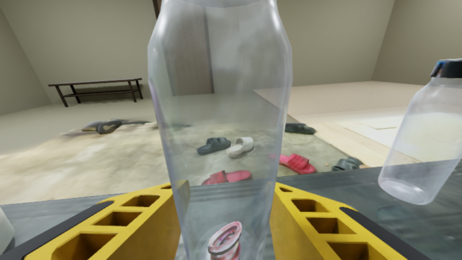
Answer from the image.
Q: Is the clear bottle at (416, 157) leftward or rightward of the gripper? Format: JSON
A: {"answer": "right"}
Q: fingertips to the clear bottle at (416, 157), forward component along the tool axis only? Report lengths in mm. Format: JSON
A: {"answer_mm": 63}
